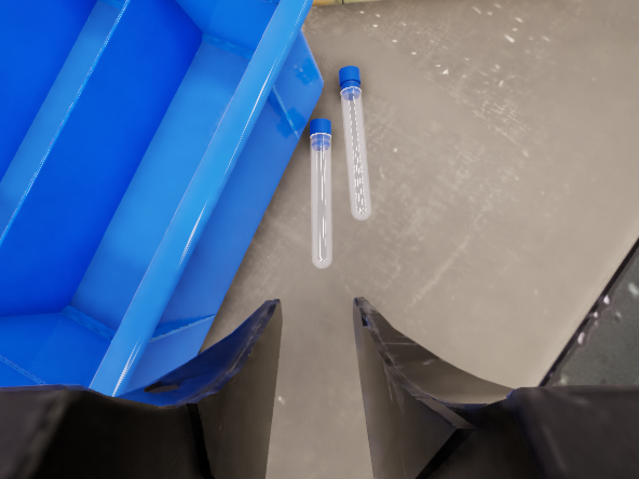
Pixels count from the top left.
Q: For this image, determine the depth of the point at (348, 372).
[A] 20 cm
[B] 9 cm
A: A
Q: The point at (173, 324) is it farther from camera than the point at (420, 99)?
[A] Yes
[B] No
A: B
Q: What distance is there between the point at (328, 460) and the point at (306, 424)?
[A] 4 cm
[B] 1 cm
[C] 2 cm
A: C
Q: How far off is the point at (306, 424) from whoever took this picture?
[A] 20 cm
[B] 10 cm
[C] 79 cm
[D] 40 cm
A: A
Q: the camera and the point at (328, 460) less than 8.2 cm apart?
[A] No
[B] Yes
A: A
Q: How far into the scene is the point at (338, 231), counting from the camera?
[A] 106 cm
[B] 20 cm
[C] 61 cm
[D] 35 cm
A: B
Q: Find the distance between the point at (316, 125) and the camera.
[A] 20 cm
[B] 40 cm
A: A
